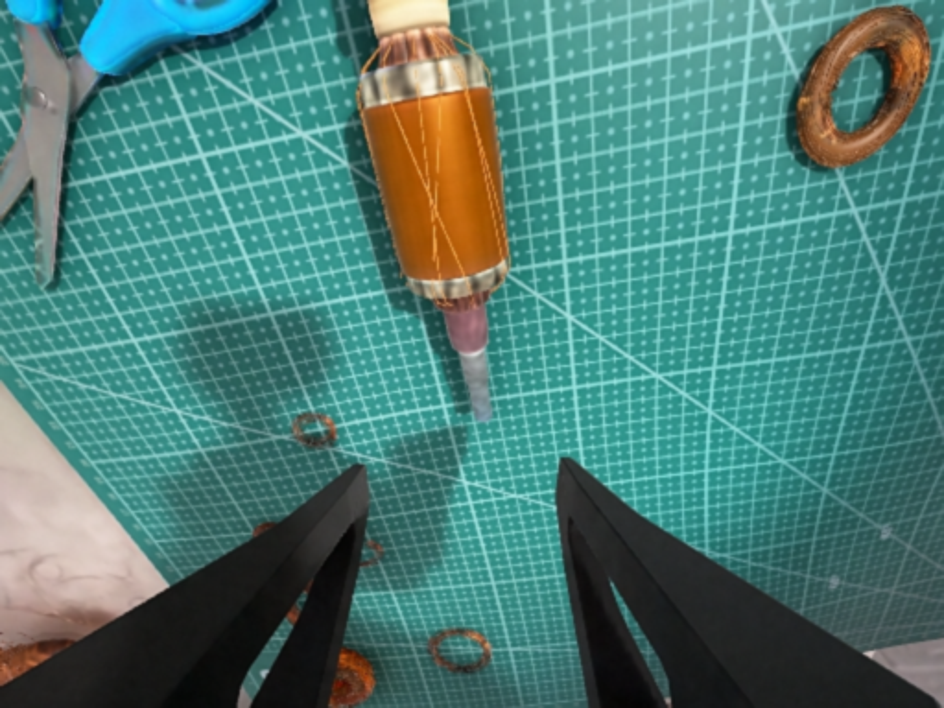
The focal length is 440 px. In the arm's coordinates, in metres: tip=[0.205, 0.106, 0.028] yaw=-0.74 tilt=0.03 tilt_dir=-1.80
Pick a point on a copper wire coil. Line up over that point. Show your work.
Copper wire coil: pixel (825, 72)
Spot straight below the gripper: (463, 369)
Offset right in the image ≈ 0.094 m
Offset up in the image ≈ 0.097 m
Image right, in the arm's axes = (cos(yaw), sin(yaw)) = (cos(-0.74), sin(-0.74)) = (0.738, -0.674)
Image up, in the arm's axes = (-sin(yaw), cos(yaw)) = (0.674, 0.738)
Move = offset right * image right + offset up * image up = 0.094 * (0.738, -0.674) + 0.097 * (0.674, 0.738) = (0.135, 0.008) m
Target = tip + move = (0.205, 0.106) + (0.135, 0.008) = (0.340, 0.114) m
Distance to move = sqrt(0.135^2 + 0.008^2) = 0.135 m
Lined up before the move (within 0.02 m)? 0.135 >= 0.02, so no
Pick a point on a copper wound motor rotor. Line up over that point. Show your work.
Copper wound motor rotor: pixel (419, 69)
Spot straight below the gripper: (463, 369)
Offset right in the image ≈ -0.010 m
Offset up in the image ≈ 0.094 m
Image right, in the arm's axes = (cos(yaw), sin(yaw)) = (cos(-0.74), sin(-0.74)) = (0.738, -0.674)
Image up, in the arm's axes = (-sin(yaw), cos(yaw)) = (0.674, 0.738)
Move = offset right * image right + offset up * image up = -0.010 * (0.738, -0.674) + 0.094 * (0.674, 0.738) = (0.056, 0.076) m
Target = tip + move = (0.205, 0.106) + (0.056, 0.076) = (0.261, 0.182) m
Distance to move = sqrt(0.056^2 + 0.076^2) = 0.094 m
Lined up before the move (within 0.02 m)? 0.094 >= 0.02, so no
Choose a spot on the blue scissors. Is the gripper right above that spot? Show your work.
Blue scissors: pixel (142, 28)
Spot straight below the gripper: (463, 369)
Offset right in the image ≈ -0.081 m
Offset up in the image ≈ 0.103 m
Image right, in the arm's axes = (cos(yaw), sin(yaw)) = (cos(-0.74), sin(-0.74)) = (0.738, -0.674)
Image up, in the arm's axes = (-sin(yaw), cos(yaw)) = (0.674, 0.738)
Move = offset right * image right + offset up * image up = -0.081 * (0.738, -0.674) + 0.103 * (0.674, 0.738) = (0.010, 0.131) m
Target = tip + move = (0.205, 0.106) + (0.010, 0.131) = (0.215, 0.237) m
Distance to move = sqrt(0.010^2 + 0.131^2) = 0.131 m
Lined up (within 0.02 m)? 0.131 >= 0.02, so no
